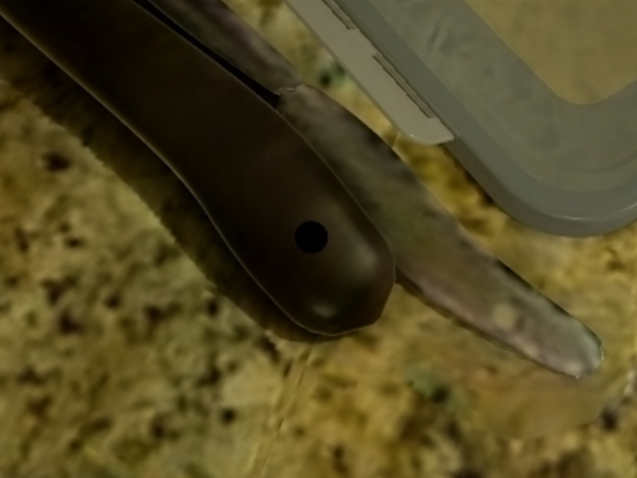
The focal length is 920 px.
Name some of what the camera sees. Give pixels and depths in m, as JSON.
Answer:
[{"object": "dark brown spoon", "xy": [151, 94], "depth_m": 0.242}, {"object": "knife", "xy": [504, 307], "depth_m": 0.239}]

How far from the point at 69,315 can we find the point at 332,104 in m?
0.09

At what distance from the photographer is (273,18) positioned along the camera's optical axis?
278 mm

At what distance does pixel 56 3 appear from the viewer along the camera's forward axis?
0.25 metres

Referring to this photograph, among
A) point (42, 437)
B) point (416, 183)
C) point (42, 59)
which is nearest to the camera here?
point (42, 437)

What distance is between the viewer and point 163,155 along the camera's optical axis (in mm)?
243

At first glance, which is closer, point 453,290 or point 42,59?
point 453,290

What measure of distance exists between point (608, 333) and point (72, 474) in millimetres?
140

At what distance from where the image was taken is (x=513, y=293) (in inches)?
9.48

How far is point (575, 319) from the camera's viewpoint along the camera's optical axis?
238mm

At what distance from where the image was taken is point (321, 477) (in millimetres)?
227

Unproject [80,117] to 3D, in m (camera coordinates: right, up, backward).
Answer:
(-0.067, 0.035, -0.267)

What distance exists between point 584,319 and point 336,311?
2.60 inches

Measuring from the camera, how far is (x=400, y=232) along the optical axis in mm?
247

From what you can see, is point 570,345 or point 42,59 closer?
point 570,345

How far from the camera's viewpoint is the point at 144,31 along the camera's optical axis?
0.815 feet

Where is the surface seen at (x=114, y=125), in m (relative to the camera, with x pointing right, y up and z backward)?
(-0.058, 0.032, -0.265)
